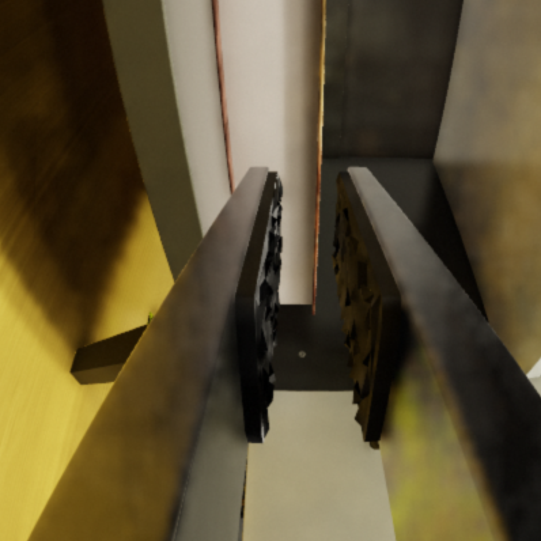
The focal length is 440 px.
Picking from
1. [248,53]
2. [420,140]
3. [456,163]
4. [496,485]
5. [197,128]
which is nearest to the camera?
[496,485]

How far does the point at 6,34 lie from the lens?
186 mm

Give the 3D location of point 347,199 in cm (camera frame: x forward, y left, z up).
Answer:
(7.2, -1.3, 1.2)

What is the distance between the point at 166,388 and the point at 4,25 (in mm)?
250

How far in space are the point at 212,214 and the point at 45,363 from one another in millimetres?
184

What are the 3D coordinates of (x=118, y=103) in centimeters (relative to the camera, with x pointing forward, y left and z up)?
(35.8, 13.9, 14.6)

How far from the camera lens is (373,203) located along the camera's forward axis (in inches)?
2.60

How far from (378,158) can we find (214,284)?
45.8 centimetres

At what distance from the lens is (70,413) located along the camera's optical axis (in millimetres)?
286

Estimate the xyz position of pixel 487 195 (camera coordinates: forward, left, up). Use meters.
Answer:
(0.316, -0.174, 0.058)

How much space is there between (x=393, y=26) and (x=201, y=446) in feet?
1.366

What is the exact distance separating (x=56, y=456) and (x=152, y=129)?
10.00 inches

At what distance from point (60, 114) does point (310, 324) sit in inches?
9.37

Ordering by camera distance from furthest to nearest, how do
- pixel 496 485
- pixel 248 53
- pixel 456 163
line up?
pixel 456 163, pixel 248 53, pixel 496 485

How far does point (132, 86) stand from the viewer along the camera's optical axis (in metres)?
0.100

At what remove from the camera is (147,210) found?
457mm

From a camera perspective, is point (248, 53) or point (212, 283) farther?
point (248, 53)

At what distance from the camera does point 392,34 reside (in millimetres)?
355

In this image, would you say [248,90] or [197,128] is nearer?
[197,128]

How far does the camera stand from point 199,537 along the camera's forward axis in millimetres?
25

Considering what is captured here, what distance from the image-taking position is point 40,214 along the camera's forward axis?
0.250m

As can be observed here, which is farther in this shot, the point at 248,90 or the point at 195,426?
the point at 248,90

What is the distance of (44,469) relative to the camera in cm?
24.3
